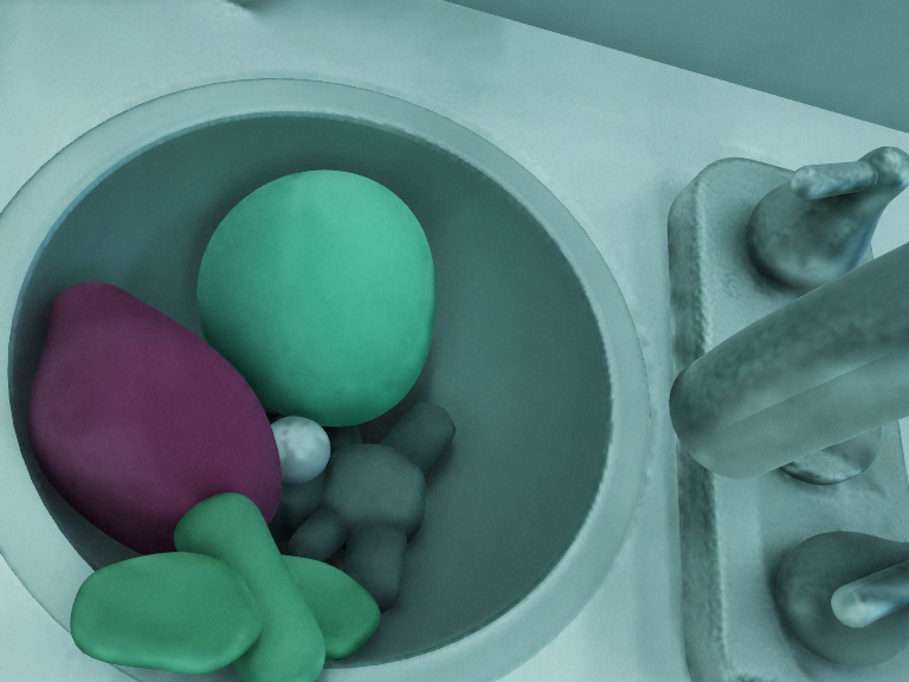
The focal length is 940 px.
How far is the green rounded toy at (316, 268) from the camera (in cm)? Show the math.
Actual size ≈ 6.4 cm
Endpoints: (316, 170), (316, 421)
Apparent size = 421 − 170 = 251 px
Distance from the camera = focal length × actual size ÷ apparent size = 940 × 6.4 ÷ 251 = 24.0 cm
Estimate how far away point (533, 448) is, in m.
0.264
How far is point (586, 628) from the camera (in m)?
0.216
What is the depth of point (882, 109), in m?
0.319
